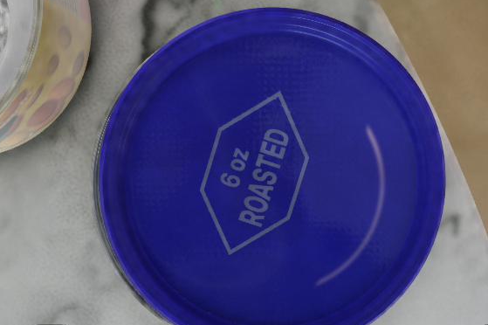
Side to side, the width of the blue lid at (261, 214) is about 8.6 cm.
